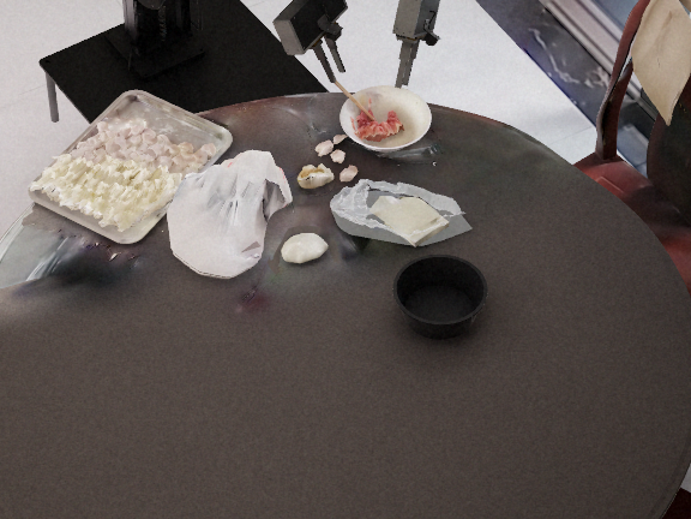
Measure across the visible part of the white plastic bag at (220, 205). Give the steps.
Physical size ≈ 18.8 cm
Endpoints: (180, 183), (265, 230)
Size in the image = √((265 - 180)² + (230 - 183)²) = 97 px
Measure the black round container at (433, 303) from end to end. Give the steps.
Physical size ≈ 16.5 cm
Endpoints: (423, 256), (462, 333)
Size in the image = √((462 - 423)² + (333 - 256)²) = 86 px
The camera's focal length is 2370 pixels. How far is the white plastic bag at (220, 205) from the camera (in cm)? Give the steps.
Depth = focal length · physical size / size in the image = 2370 · 18.8 / 97 = 459.3 cm
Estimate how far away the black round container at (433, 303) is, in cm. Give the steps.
Depth = focal length · physical size / size in the image = 2370 · 16.5 / 86 = 454.7 cm
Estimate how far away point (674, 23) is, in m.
4.703
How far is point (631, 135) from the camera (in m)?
5.703
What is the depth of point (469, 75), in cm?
586.4
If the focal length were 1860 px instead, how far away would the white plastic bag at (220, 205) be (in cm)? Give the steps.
Depth = focal length · physical size / size in the image = 1860 · 18.8 / 97 = 360.5 cm
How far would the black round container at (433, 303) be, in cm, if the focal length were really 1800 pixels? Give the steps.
Depth = focal length · physical size / size in the image = 1800 · 16.5 / 86 = 345.3 cm
